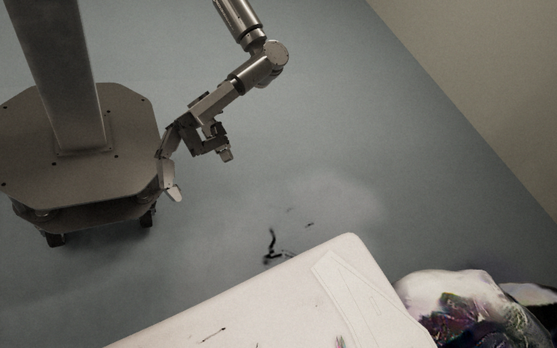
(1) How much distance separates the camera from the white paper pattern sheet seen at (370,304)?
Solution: ~2.5 ft
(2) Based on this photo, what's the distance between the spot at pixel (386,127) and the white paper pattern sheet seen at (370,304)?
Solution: ~6.0 ft
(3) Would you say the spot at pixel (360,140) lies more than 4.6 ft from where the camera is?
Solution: yes
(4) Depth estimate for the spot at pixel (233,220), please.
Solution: ~5.3 ft
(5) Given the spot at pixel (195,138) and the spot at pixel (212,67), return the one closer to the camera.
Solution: the spot at pixel (195,138)
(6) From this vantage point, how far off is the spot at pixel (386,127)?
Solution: ~7.8 ft
